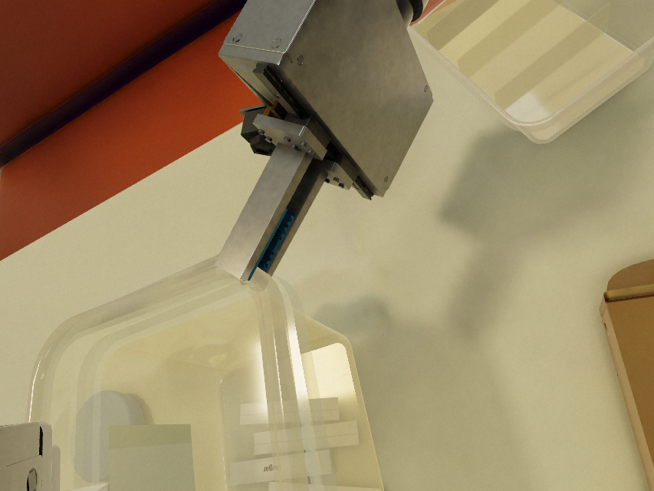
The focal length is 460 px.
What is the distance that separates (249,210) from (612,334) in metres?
0.235

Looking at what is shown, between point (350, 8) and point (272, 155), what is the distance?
8.8 centimetres

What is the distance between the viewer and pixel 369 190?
32.2 cm

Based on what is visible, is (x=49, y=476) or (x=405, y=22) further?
(x=405, y=22)

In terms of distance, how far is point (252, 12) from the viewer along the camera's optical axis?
227 millimetres

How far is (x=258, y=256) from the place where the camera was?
10.09 inches

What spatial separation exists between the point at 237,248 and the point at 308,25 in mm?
121

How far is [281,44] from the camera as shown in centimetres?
20.9

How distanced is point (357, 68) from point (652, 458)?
0.267 m

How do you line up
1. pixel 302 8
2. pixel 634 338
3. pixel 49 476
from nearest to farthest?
pixel 49 476, pixel 302 8, pixel 634 338

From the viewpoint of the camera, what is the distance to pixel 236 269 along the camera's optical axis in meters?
0.254

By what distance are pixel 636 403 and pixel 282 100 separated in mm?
258

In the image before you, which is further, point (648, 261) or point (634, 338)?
point (648, 261)

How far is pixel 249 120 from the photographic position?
290 mm

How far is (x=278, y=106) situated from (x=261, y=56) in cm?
3.6

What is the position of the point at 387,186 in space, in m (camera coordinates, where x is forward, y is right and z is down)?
(0.324, 0.042, -0.042)

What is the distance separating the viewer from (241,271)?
25.2 cm

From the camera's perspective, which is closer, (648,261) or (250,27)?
(250,27)

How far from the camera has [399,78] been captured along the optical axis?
288 millimetres

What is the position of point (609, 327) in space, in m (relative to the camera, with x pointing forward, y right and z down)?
(0.293, 0.179, 0.052)

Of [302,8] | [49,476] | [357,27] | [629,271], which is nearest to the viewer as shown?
[49,476]

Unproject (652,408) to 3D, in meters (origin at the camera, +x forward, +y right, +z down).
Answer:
(0.258, 0.182, 0.091)

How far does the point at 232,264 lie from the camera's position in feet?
0.841
